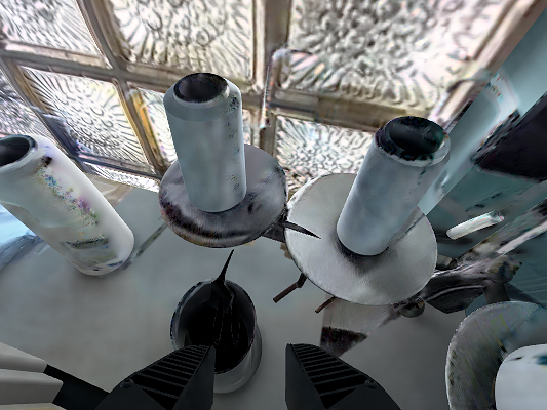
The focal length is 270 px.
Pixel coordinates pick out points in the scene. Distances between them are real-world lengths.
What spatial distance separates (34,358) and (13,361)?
3.3cm

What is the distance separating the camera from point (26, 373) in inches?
8.92

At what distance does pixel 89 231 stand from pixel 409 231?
0.30 m

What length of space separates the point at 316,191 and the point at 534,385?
0.17 meters

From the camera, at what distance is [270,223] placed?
0.23 metres

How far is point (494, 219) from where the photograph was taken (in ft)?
0.68

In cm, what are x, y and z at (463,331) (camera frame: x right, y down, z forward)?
(11.1, 7.5, 16.8)

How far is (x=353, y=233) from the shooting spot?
19.8cm

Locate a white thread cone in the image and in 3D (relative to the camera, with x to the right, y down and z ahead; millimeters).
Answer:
(377, 200), at (59, -3, 161)

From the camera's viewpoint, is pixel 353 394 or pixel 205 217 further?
pixel 205 217

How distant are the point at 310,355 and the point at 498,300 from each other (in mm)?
168

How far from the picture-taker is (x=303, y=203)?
247 mm

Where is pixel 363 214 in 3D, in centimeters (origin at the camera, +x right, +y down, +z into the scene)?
(5.7, 0.6, 17.7)

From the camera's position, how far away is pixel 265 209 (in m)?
0.24

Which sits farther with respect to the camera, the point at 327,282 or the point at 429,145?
the point at 327,282

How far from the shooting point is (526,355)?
145 mm

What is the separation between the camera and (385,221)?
0.17 meters

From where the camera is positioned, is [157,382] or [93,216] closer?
[157,382]
